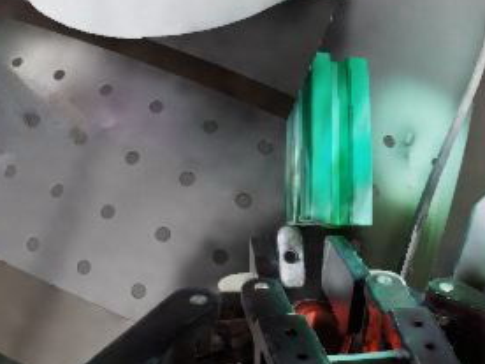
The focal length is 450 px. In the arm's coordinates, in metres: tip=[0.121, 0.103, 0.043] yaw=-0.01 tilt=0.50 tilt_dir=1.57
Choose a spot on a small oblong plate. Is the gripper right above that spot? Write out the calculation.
Small oblong plate: at (289, 234)
Going straight down, the gripper lands at: (289, 262)
Error right in the picture ≈ 0.000 m
Error up in the picture ≈ 0.011 m
Picture right, in the arm's axes = (cos(yaw), sin(yaw)) = (cos(-0.01), sin(-0.01)) = (1.000, -0.010)
Picture up, in the arm's axes = (-sin(yaw), cos(yaw)) = (0.010, 1.000)
Move = error right * picture right + error up * picture up = 0.000 * (1.000, -0.010) + 0.011 * (0.010, 1.000) = (0.000, 0.011) m
New position = tip + move = (0.121, 0.103) + (0.000, 0.011) = (0.121, 0.114) m
Distance to move = sqrt(0.000^2 + 0.011^2) = 0.011 m
Lined up (within 0.02 m)? 0.011 < 0.02, so yes
